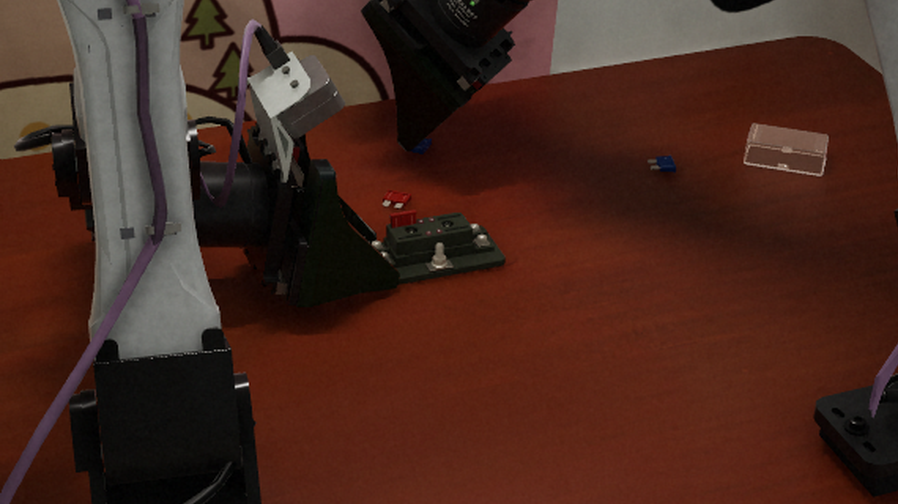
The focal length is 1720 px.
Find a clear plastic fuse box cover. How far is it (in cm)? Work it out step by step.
Pixel: (790, 148)
Edges: (747, 143), (825, 155)
Size in the image = √((825 − 747)² + (155 − 143)²) = 79 px
Physical size ≈ 6.1 cm
Distance = focal length × physical size / size in the image = 1720 × 6.1 / 79 = 132.8 cm
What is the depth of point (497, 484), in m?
1.034
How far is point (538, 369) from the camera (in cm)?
113.1
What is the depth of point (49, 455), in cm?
104.0
